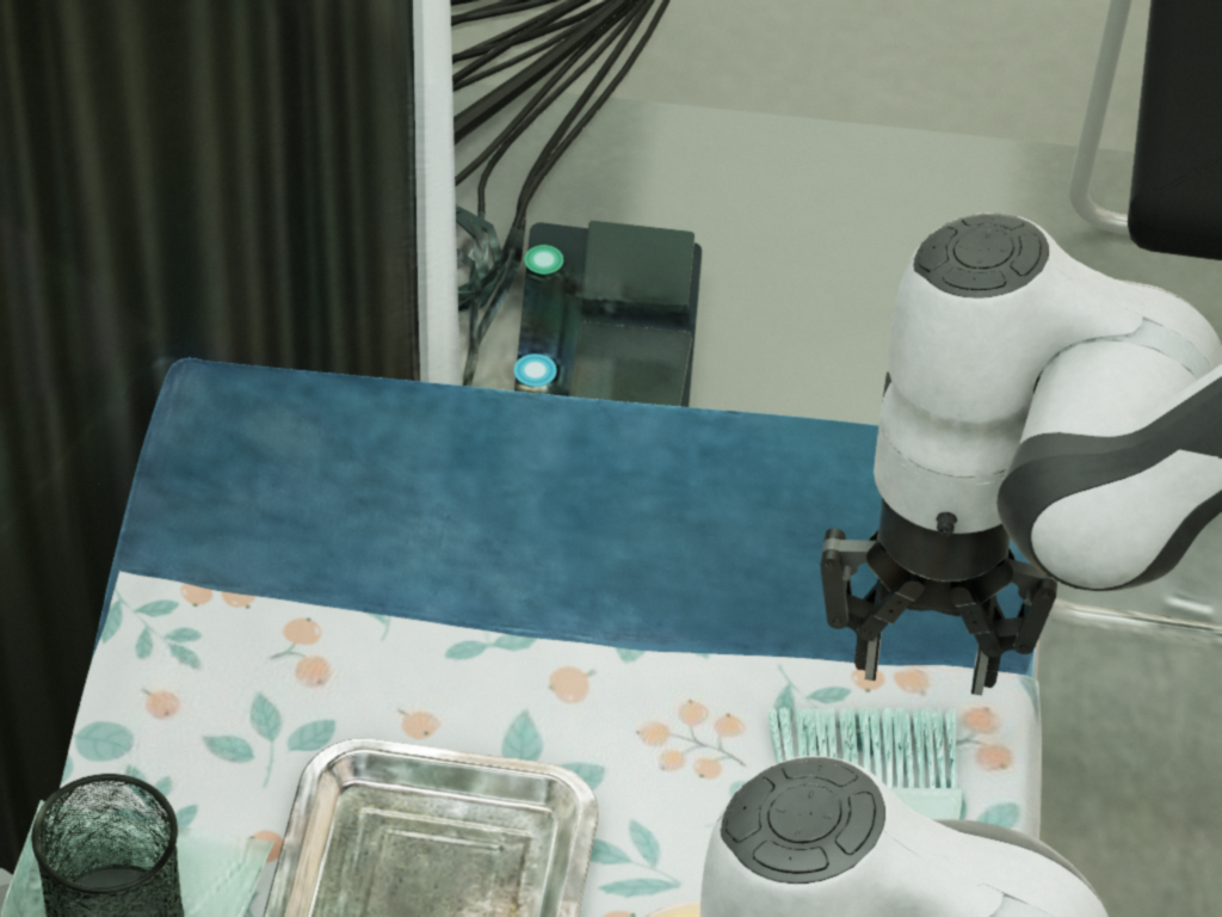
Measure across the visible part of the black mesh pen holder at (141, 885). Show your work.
Physical size ~ 8.4 cm
Opposite edges: (32, 845), (176, 845)
Size in the image = 176 - 32 = 144 px
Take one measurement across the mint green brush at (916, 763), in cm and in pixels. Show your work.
Physical size ~ 4.5 cm
Opposite edges: (885, 766), (955, 760)
Size in the image = sqrt((955 - 885)**2 + (766 - 760)**2) = 70 px
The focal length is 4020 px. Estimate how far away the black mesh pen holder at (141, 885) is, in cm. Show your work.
Depth = focal length * physical size / size in the image = 4020 * 8.4 / 144 = 234.5 cm
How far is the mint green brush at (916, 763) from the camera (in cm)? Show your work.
Depth = focal length * physical size / size in the image = 4020 * 4.5 / 70 = 258.4 cm
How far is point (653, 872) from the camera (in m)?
2.48
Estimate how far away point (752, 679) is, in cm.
257.6
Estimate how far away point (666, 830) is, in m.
2.50
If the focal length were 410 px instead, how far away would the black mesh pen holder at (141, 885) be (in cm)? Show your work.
Depth = focal length * physical size / size in the image = 410 * 8.4 / 144 = 23.9 cm
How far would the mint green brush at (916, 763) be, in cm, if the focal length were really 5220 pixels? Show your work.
Depth = focal length * physical size / size in the image = 5220 * 4.5 / 70 = 335.6 cm
